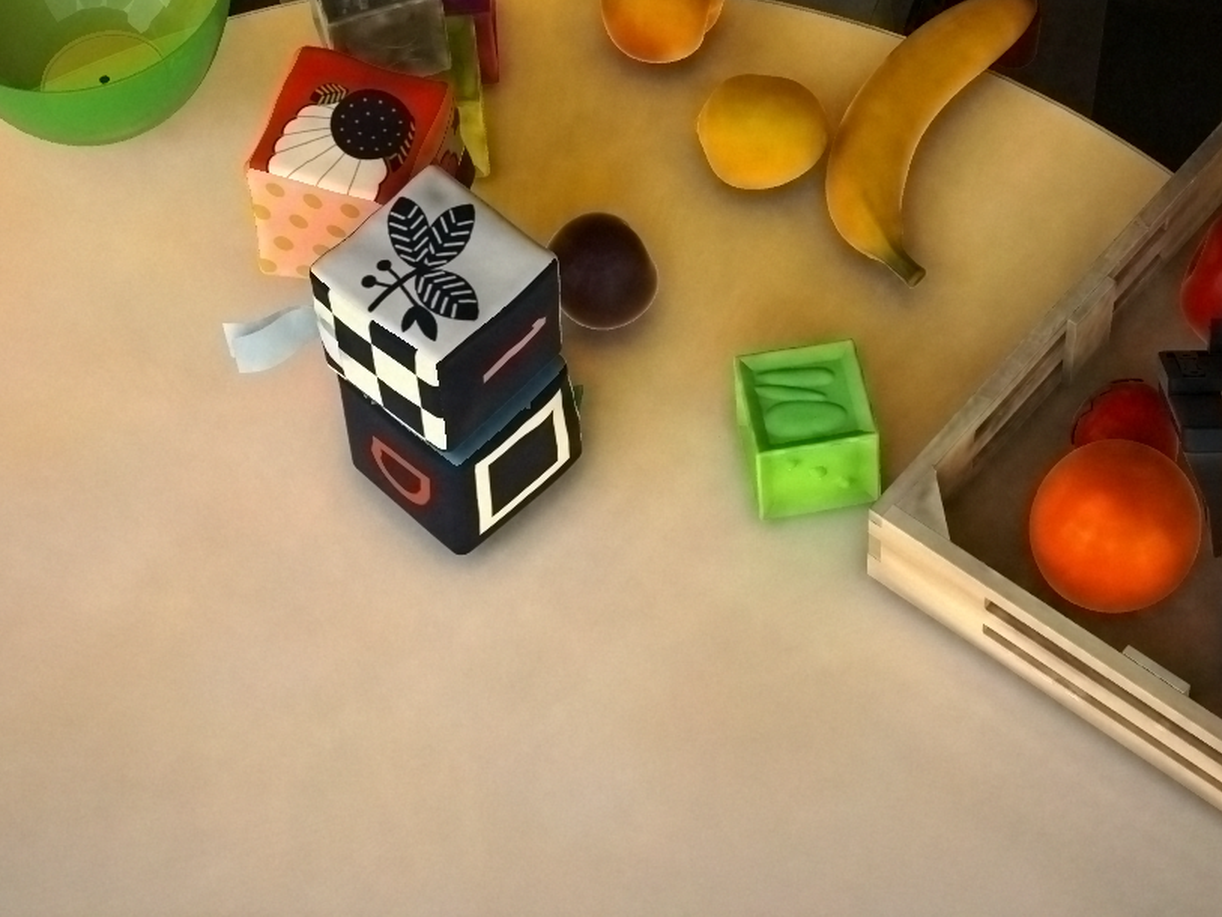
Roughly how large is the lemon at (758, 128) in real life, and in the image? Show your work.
Physical span ~ 5.9 cm
Opposite edges: (706, 155), (818, 99)
Span in the image = sqrt((818 - 706)**2 + (155 - 99)**2) = 125 px
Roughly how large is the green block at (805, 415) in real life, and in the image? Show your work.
Physical span ~ 7.5 cm
Opposite edges: (794, 347), (822, 509)
Span in the image = sqrt((822 - 794)**2 + (509 - 347)**2) = 164 px
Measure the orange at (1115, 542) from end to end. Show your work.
Physical span ~ 7.4 cm
Opposite edges: (1115, 438), (1115, 612)
Span in the image = 612 - 438 = 174 px
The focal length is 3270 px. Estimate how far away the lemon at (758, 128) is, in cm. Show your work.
Depth = focal length * physical span / span in the image = 3270 * 5.9 / 125 = 154.3 cm
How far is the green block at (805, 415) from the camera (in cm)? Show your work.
Depth = focal length * physical span / span in the image = 3270 * 7.5 / 164 = 149.5 cm
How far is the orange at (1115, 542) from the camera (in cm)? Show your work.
Depth = focal length * physical span / span in the image = 3270 * 7.4 / 174 = 139.1 cm
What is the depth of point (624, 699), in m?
1.424
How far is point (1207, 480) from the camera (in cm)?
128.6
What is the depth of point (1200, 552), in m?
1.434
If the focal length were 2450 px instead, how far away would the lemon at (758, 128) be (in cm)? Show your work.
Depth = focal length * physical span / span in the image = 2450 * 5.9 / 125 = 115.6 cm
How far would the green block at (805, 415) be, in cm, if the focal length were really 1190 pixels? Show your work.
Depth = focal length * physical span / span in the image = 1190 * 7.5 / 164 = 54.4 cm
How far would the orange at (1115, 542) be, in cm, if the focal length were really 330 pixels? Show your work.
Depth = focal length * physical span / span in the image = 330 * 7.4 / 174 = 14.0 cm
